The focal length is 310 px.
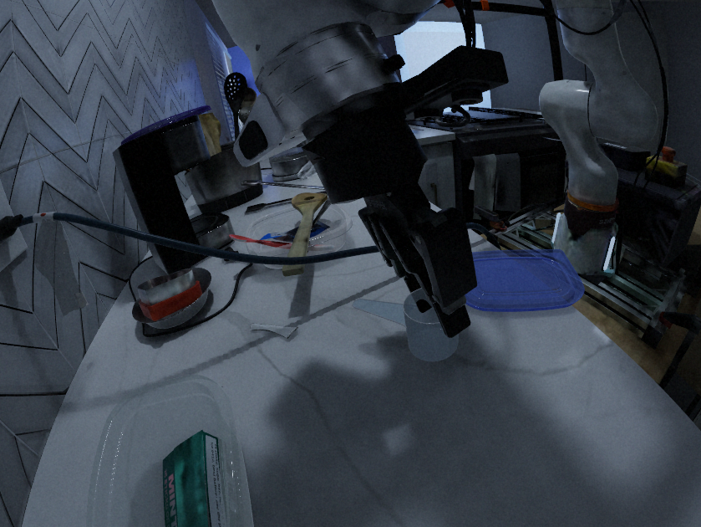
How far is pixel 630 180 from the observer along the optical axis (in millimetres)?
513

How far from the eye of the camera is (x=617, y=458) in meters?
0.136

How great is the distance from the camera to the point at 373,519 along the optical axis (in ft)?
0.512

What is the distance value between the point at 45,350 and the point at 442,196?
148.4cm

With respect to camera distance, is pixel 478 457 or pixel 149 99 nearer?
pixel 478 457

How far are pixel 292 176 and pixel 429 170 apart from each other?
2.281ft

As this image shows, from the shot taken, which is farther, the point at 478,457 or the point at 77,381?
the point at 77,381

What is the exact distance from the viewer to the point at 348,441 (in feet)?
0.699

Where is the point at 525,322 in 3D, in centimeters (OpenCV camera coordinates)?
(18.0, 6.0, 28.1)

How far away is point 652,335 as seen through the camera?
1.195 ft

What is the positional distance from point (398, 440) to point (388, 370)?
0.072 meters

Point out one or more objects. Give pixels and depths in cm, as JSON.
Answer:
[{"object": "frosted measuring scoop", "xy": [432, 338], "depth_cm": 23.3}, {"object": "heart shaped cookie cutter", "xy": [154, 305], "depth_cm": 33.3}, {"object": "blue plastic lid", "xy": [525, 293], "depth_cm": 30.8}, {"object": "power cable", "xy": [48, 215], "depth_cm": 22.0}]

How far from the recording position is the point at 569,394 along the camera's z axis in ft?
0.653

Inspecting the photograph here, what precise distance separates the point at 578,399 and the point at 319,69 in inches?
11.93

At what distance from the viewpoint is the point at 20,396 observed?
0.614 ft

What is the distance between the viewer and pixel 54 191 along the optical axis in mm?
329

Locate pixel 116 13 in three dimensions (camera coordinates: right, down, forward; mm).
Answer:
(-667, -718, 503)
